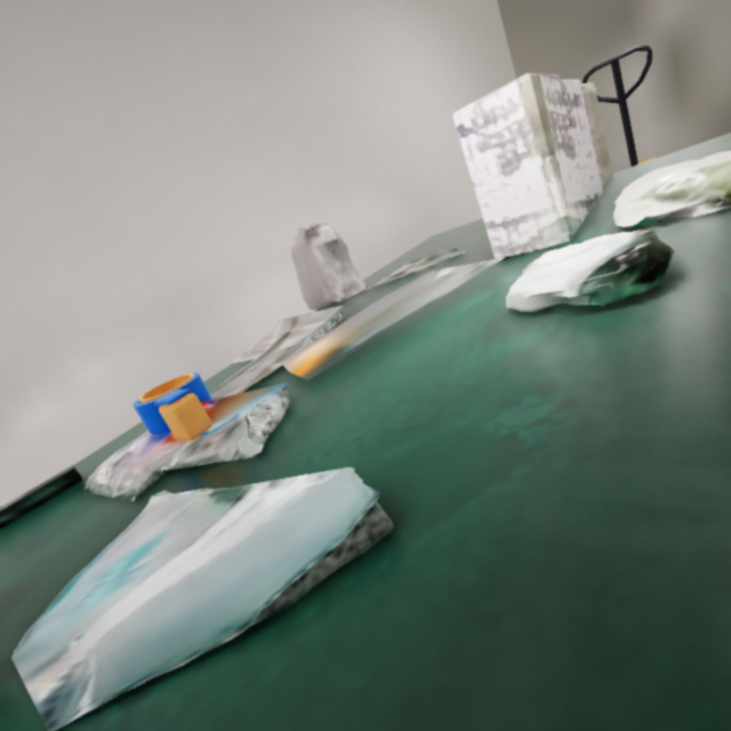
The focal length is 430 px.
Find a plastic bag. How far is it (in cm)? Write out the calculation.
Location: (244, 546)
Edges: (13, 661), (360, 478)
Size in the image = √((360 - 13)² + (661 - 478)²) = 392 px
True size ≈ 28.9 cm
Depth = focal length · true size / size in the image = 430 · 28.9 / 392 = 31.7 cm
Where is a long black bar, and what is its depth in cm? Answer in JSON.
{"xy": [7, 516], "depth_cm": 59.3}
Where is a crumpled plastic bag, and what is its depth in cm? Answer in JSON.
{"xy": [625, 267], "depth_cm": 45.2}
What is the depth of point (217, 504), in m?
0.333
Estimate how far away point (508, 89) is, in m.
0.728
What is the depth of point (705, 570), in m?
0.185
